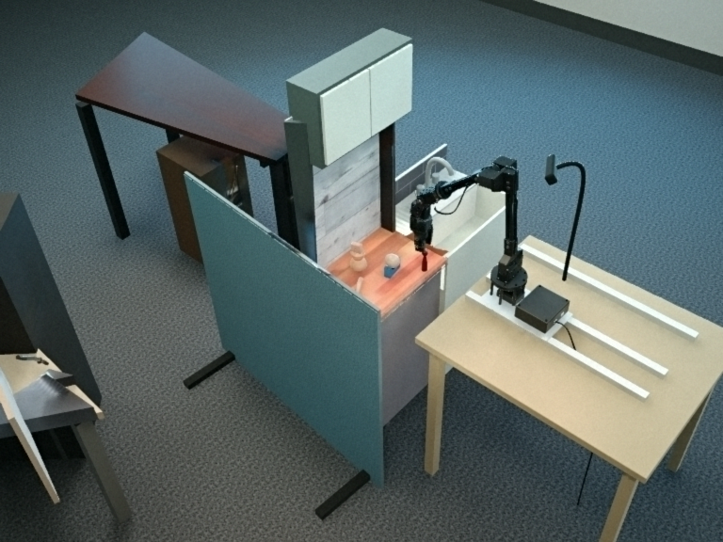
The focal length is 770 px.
I'm wondering how far the surface at (473, 342) is from the surface at (659, 539). Use feet. Return JSON.
=> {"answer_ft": 2.6}
Which is nearer in depth, the surface at (473, 342) or the surface at (112, 395)? Return JSON.
=> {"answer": "surface at (473, 342)"}
What is the direct line distance between the surface at (389, 541) and the surface at (596, 322)? Use feet. Return JSON.
=> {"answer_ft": 2.7}
